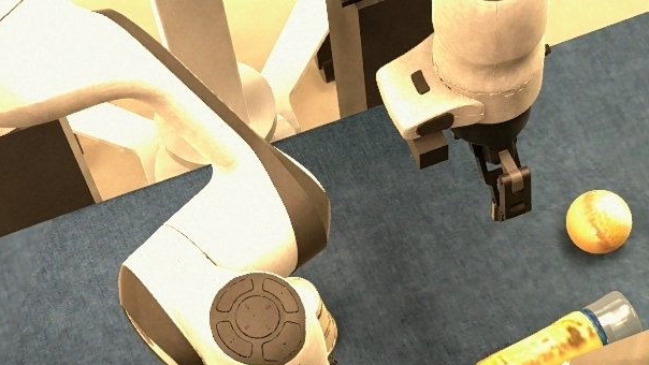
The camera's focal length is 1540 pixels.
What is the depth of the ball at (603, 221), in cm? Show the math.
Actual size ~ 6.3 cm
Endpoints: (566, 221), (631, 221)
Apparent size = 631 - 566 = 65 px
Depth = focal length * actual size / apparent size = 1540 * 6.3 / 65 = 149.3 cm
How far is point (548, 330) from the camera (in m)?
1.49
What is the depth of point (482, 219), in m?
1.60
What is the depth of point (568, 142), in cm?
163.0
